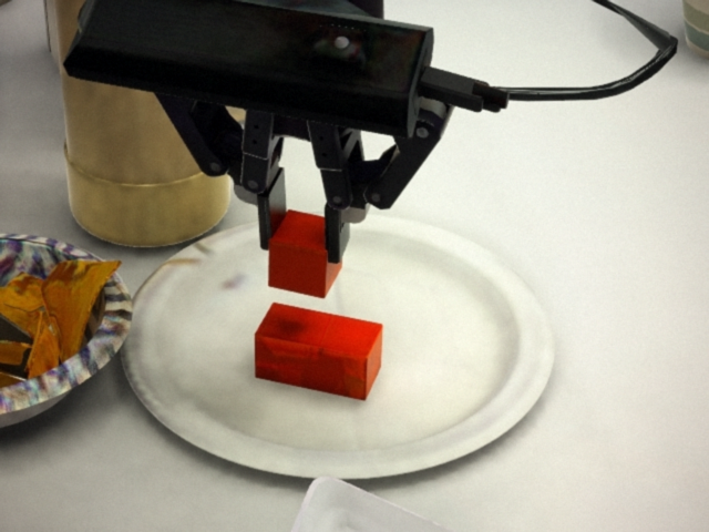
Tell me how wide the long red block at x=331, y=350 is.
Probably around 1.5 inches.
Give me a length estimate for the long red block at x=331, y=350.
About 2.6 inches.
